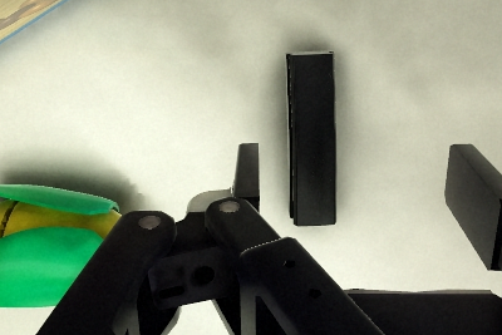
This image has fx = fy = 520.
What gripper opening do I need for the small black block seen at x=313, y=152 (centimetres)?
About 2.0 centimetres.
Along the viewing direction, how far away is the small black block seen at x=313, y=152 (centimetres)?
About 20.1 centimetres.
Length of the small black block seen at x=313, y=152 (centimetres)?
About 6.8 centimetres.
